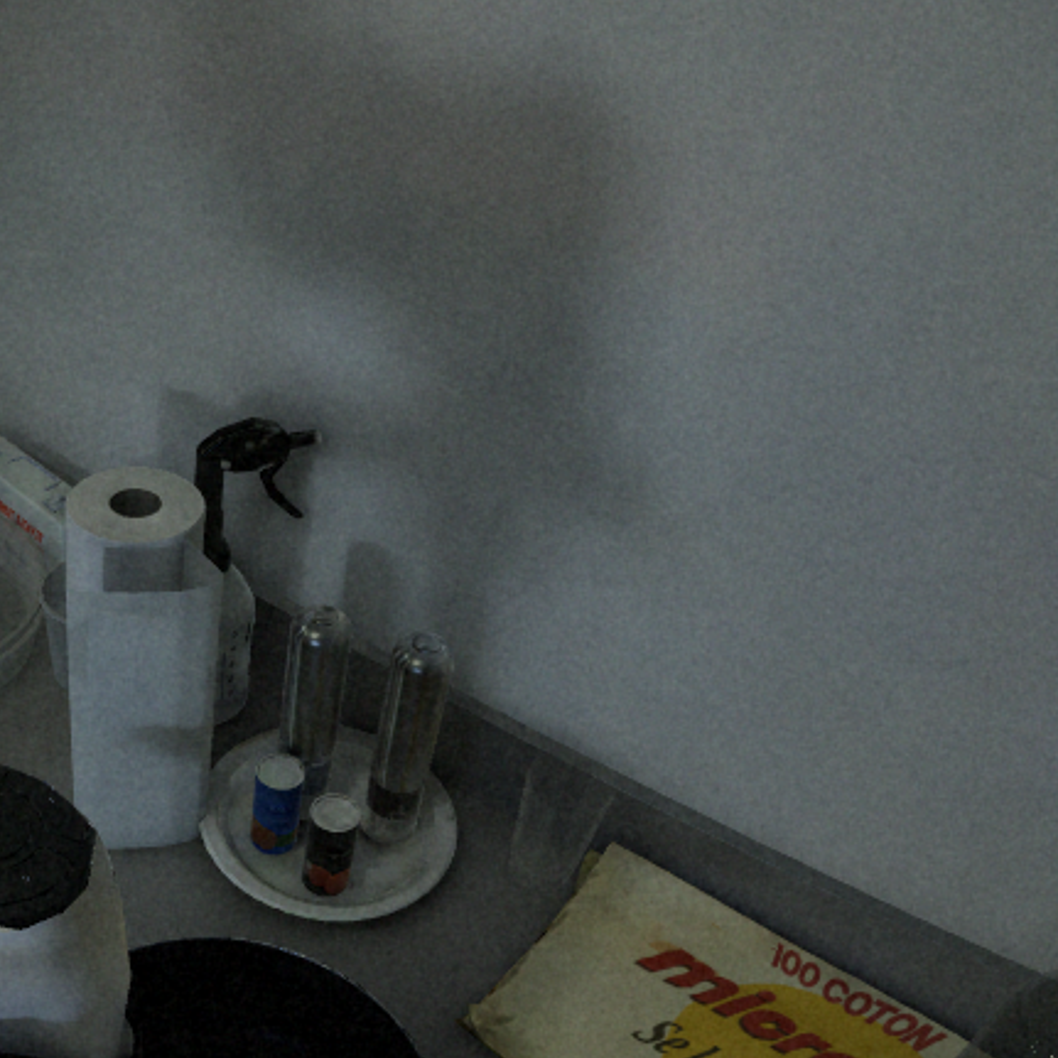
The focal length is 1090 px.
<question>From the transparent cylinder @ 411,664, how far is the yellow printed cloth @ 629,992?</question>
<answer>about 33.5 centimetres</answer>
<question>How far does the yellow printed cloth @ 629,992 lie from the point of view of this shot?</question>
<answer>about 83.1 centimetres</answer>
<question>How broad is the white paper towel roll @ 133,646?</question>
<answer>about 11.4 centimetres</answer>
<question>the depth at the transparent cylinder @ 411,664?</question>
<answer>about 83.2 centimetres</answer>
